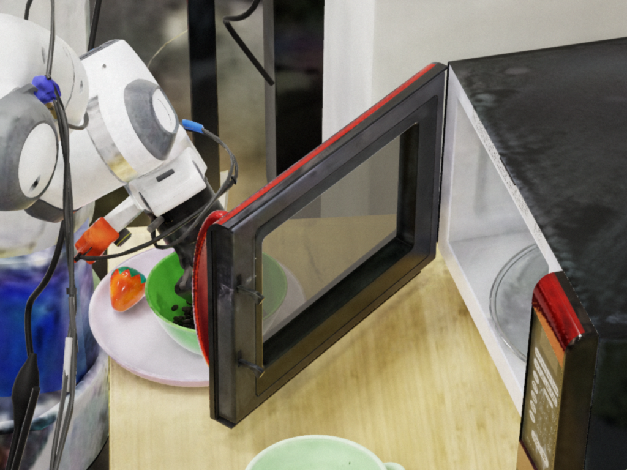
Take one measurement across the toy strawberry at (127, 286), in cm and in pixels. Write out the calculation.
Real size ≈ 5.1 cm
Edge pixels: (125, 310), (129, 266)
Apparent size = sqrt((129 - 125)^2 + (310 - 266)^2) = 44 px
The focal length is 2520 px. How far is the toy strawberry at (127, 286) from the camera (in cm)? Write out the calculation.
Depth = focal length * real size / apparent size = 2520 * 5.1 / 44 = 292.1 cm
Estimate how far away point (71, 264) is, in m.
2.28
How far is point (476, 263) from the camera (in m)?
2.87
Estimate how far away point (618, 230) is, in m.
2.54
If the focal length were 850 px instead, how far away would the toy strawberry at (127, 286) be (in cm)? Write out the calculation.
Depth = focal length * real size / apparent size = 850 * 5.1 / 44 = 98.5 cm
